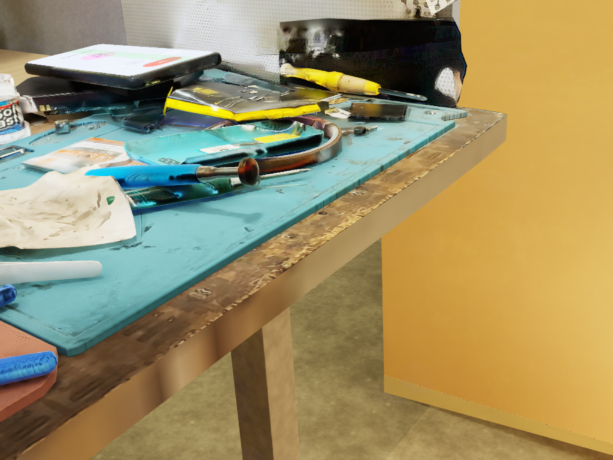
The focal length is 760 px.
### Tell me whether the blue screwdriver located at (x=163, y=172) is closer to the camera than the tweezers located at (x=9, y=277).
No.

### What is the distance between the camera and the smartphone located at (x=124, y=63), in inches? Leave out the unit.
20.7

### Who's closer to the camera, the spot at pixel (x=475, y=141) or the dirty beige cloth located at (x=57, y=220)?
dirty beige cloth located at (x=57, y=220)

### What's the camera depth reading for the turquoise phone back cover located at (x=184, y=147), in inches? Leave out the unit.
16.9

### what's the gap in depth from the spot at pixel (x=41, y=12) to the spot at pixel (x=488, y=321)
(Unit: inches) Leave out the unit.
23.7

### depth of the spot at pixel (x=388, y=417)
(Unit: inches) Leave out the unit.
58.7

